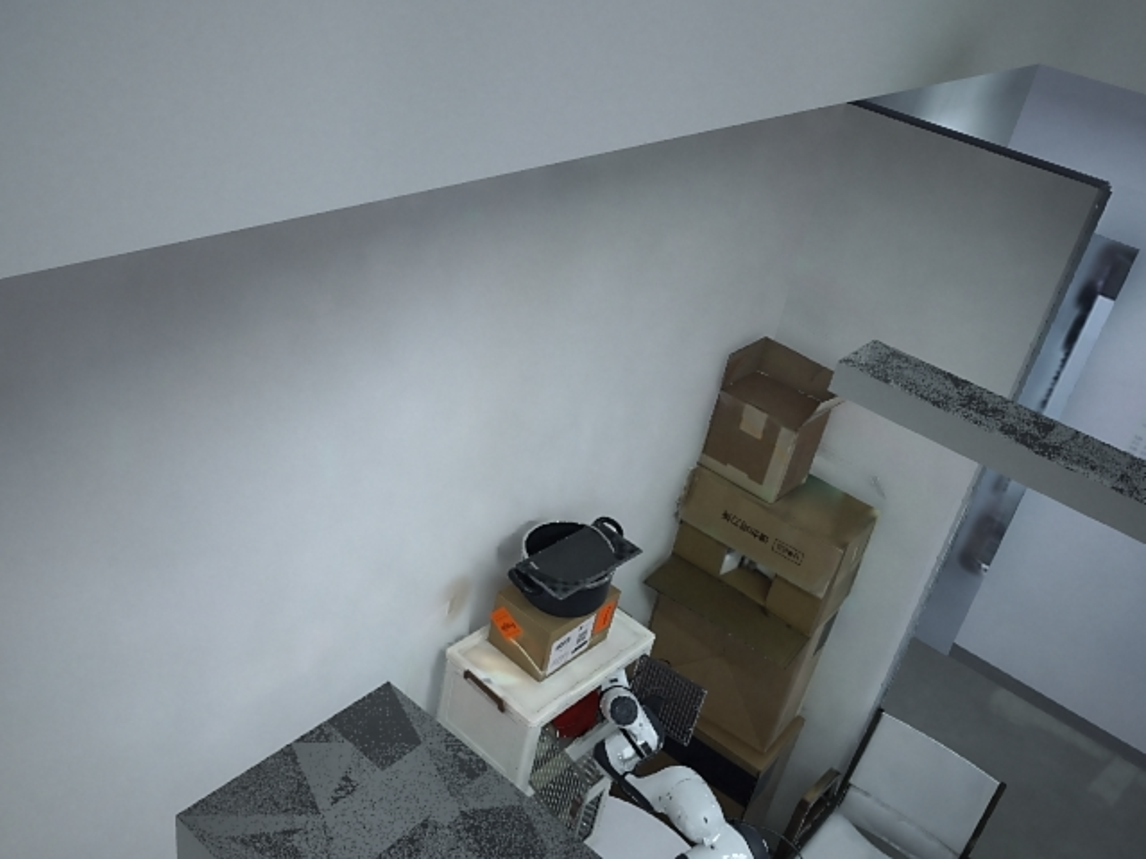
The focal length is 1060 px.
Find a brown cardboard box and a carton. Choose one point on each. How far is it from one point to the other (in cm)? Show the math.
Brown cardboard box: at (527, 646), depth ≈ 253.0 cm
Carton: at (763, 425), depth ≈ 313.5 cm
Difference in the image plane ≈ 85.5 cm
Depth difference = 313.5 - 253.0 = 60.5 cm
Total distance = sqrt(difference in the image plane^2 + depth difference^2) = sqrt(85.5^2 + 60.5^2) = 104.7 cm
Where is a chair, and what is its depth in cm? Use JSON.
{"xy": [939, 809], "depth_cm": 351.1}
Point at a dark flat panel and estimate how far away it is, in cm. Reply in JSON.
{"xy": [581, 559], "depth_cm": 252.6}
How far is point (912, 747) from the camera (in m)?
3.54
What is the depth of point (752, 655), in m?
3.45
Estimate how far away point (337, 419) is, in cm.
193.0
